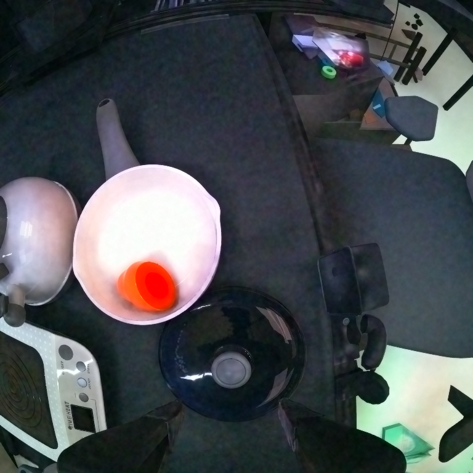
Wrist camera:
What is the distance between the camera and the toy frying pan at x=135, y=229 in centimeters? 18.8 cm
What is the distance between the camera and the black round toy pot lid at x=249, y=360 in centimeters? 15.6 cm
What is the distance between the camera and point x=2, y=248 in centimeters? 12.0 cm
What is the distance between the camera and point x=93, y=204 in centimeters? 16.9 cm
What is the distance between the camera and point x=31, y=272 in centimeters? 13.7 cm
